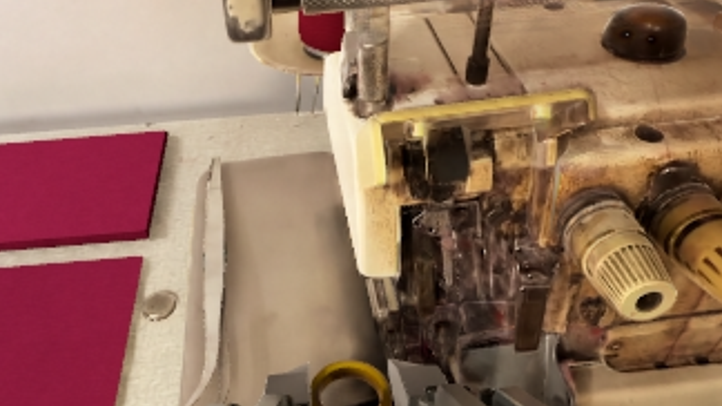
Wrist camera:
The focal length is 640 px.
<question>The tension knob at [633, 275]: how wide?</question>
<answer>1.9 centimetres.</answer>
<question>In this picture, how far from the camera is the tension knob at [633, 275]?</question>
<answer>17.0 centimetres.</answer>
